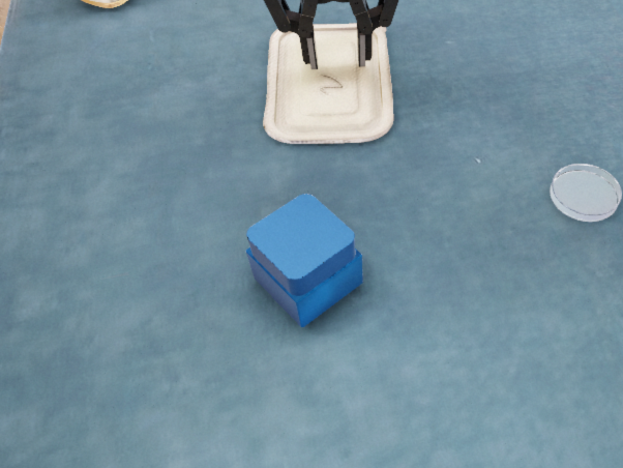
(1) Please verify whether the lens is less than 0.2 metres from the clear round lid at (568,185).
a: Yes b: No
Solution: b
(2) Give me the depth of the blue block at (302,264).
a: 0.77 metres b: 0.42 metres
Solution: b
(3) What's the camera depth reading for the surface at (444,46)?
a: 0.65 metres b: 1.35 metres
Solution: a
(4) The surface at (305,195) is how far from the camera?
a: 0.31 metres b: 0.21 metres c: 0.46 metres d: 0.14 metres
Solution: c
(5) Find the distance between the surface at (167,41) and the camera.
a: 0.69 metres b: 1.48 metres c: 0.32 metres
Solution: a
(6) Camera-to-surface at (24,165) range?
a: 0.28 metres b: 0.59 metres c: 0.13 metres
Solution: b
